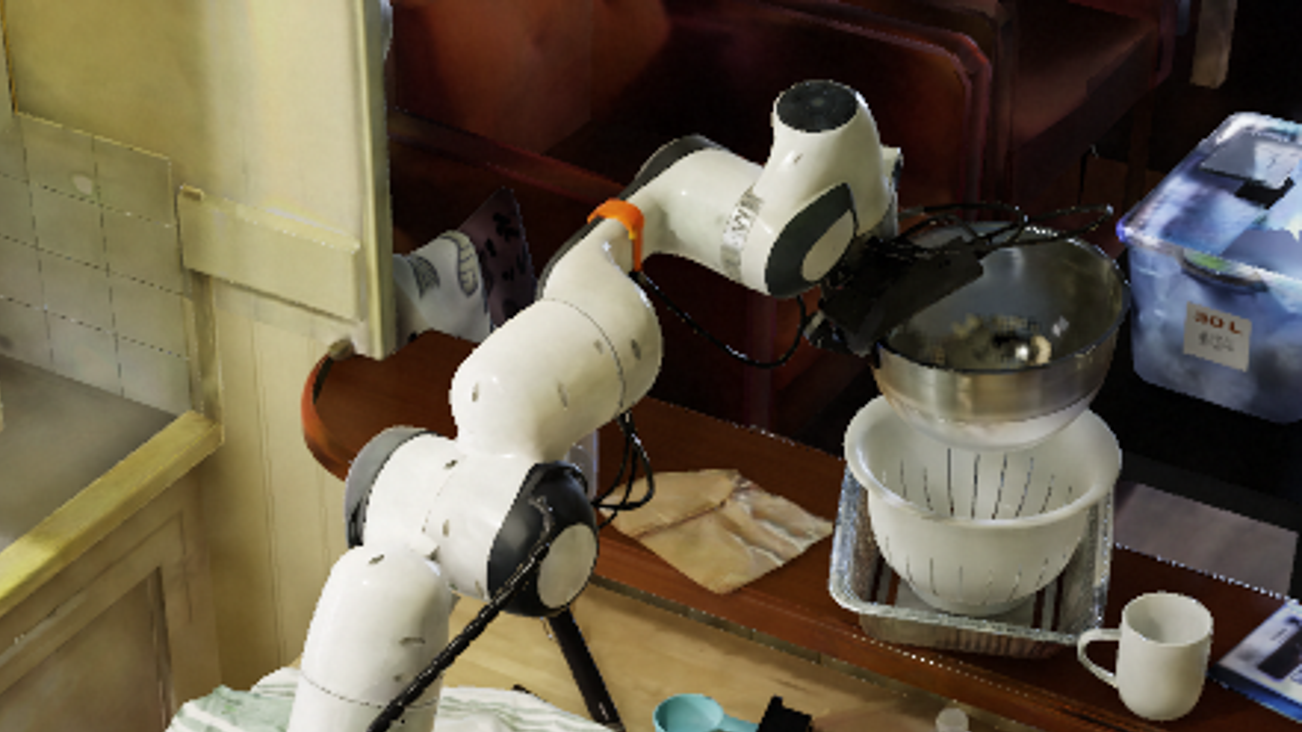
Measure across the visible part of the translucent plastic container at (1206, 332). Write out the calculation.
Actual size ≈ 36.4 cm
Opposite edges: (1211, 153), (1211, 400)
Size in pixels = 400 - 153 = 247 px
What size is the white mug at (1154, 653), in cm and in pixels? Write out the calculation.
Actual size ≈ 11.0 cm
Opposite edges: (1119, 689), (1203, 605)
Size in pixels = √((1203 - 1119)² + (689 - 605)²) = 119 px
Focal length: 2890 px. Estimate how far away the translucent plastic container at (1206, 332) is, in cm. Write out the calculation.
Distance = focal length × actual size / size in pixels = 2890 × 36.4 / 247 = 425.9 cm
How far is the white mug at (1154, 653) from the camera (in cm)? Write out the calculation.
Distance = focal length × actual size / size in pixels = 2890 × 11.0 / 119 = 267.1 cm
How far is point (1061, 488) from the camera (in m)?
2.89
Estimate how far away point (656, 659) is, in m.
3.06
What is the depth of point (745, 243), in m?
2.40
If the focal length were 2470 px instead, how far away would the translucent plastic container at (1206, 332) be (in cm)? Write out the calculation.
Distance = focal length × actual size / size in pixels = 2470 × 36.4 / 247 = 364.0 cm
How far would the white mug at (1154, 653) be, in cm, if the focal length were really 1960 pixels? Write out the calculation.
Distance = focal length × actual size / size in pixels = 1960 × 11.0 / 119 = 181.2 cm
